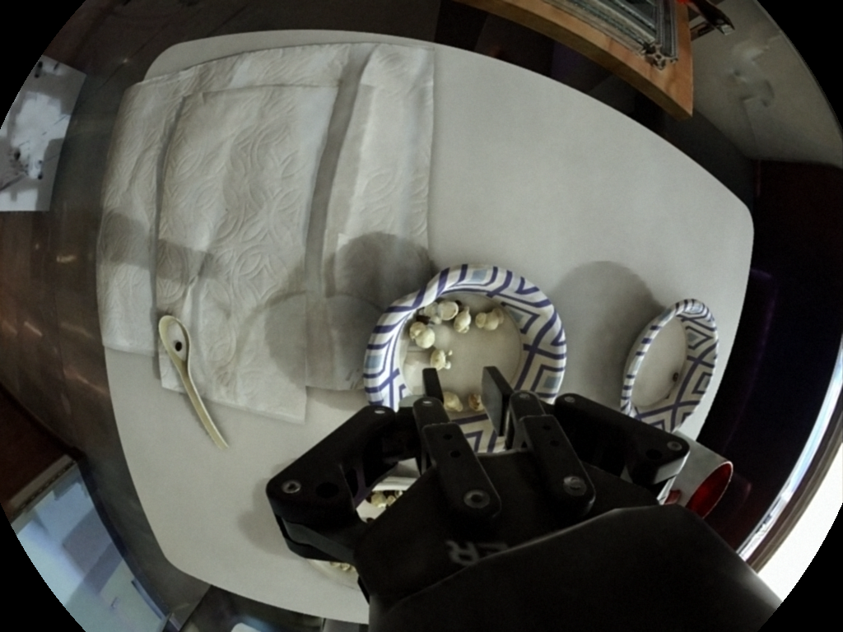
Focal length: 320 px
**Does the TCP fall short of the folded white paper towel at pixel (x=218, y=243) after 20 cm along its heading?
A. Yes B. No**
B

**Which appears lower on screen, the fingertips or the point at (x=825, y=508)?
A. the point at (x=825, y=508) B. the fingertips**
A

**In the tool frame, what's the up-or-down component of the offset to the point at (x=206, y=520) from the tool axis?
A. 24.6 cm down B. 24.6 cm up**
A

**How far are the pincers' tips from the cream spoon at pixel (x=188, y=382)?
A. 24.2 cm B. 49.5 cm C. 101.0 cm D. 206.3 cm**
A

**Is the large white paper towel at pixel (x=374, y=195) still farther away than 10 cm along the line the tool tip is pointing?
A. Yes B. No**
B

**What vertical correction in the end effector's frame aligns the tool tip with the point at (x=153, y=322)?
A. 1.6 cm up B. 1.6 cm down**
A

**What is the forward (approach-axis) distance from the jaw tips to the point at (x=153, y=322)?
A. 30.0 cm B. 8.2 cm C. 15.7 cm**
B

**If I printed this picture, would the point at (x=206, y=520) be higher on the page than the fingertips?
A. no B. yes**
A

